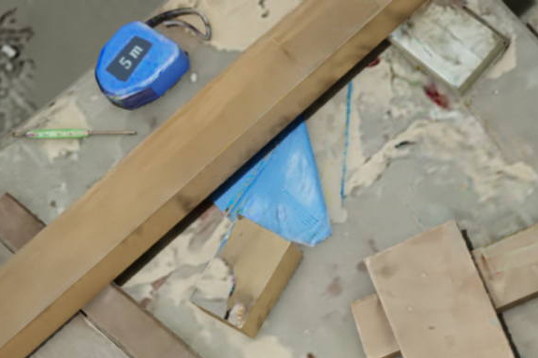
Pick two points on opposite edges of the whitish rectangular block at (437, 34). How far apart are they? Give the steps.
True span ≈ 7.5 cm
Endpoints: (412, 14), (484, 70)
Span in the image = √((484 - 412)² + (70 - 14)²) = 91 px
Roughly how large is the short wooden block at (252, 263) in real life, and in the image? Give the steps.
True span ≈ 8.1 cm
Endpoints: (219, 321), (272, 231)
Span in the image = √((272 - 219)² + (321 - 231)²) = 104 px
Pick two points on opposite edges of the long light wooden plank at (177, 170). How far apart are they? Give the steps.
True span ≈ 6.8 cm
Endpoints: (147, 136), (203, 199)
Span in the image = √((203 - 147)² + (199 - 136)²) = 84 px
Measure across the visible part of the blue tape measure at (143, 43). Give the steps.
True span ≈ 6.4 cm
Endpoints: (125, 24), (177, 79)
Span in the image = √((177 - 125)² + (79 - 24)²) = 76 px
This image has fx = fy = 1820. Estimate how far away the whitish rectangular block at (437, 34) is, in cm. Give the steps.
Distance = focal length × true span / span in the image = 1820 × 7.5 / 91 = 150.0 cm
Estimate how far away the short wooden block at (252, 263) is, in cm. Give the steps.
Distance = focal length × true span / span in the image = 1820 × 8.1 / 104 = 141.8 cm
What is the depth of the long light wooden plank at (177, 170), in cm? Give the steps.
Distance = focal length × true span / span in the image = 1820 × 6.8 / 84 = 147.3 cm
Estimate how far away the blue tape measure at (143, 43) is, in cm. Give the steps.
Distance = focal length × true span / span in the image = 1820 × 6.4 / 76 = 153.3 cm
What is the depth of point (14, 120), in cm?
244.0
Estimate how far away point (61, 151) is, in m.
1.543
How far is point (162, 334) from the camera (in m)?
1.436
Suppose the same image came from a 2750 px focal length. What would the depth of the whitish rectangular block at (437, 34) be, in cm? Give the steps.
Distance = focal length × true span / span in the image = 2750 × 7.5 / 91 = 226.6 cm
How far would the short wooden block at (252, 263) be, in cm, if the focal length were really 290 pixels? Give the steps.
Distance = focal length × true span / span in the image = 290 × 8.1 / 104 = 22.6 cm
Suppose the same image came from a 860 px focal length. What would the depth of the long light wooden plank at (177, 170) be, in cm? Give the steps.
Distance = focal length × true span / span in the image = 860 × 6.8 / 84 = 69.6 cm
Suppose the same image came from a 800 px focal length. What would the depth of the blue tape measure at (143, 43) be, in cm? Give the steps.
Distance = focal length × true span / span in the image = 800 × 6.4 / 76 = 67.4 cm
